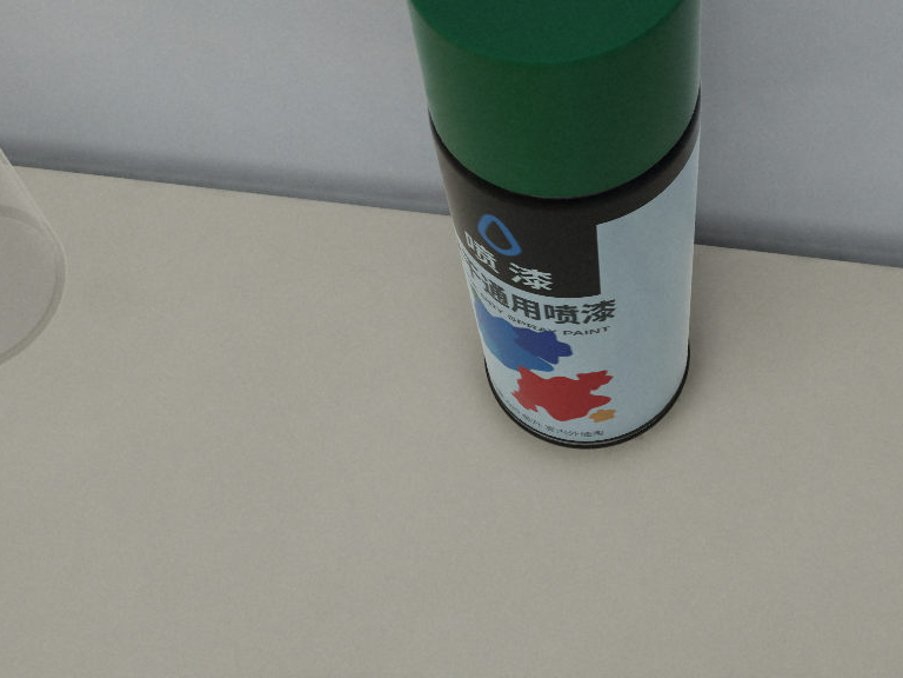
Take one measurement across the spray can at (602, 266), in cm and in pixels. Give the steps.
Actual size ≈ 6.0 cm
Opposite edges: (466, 279), (692, 258)
Apparent size = √((692 − 466)² + (279 − 258)²) = 227 px
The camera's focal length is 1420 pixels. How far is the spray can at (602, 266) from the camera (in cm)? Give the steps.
Depth = focal length × actual size / apparent size = 1420 × 6.0 / 227 = 37.5 cm
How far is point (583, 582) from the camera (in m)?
0.426
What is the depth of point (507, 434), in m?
0.451
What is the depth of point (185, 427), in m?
0.464
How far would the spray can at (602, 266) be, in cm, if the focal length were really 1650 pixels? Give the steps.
Depth = focal length × actual size / apparent size = 1650 × 6.0 / 227 = 43.6 cm
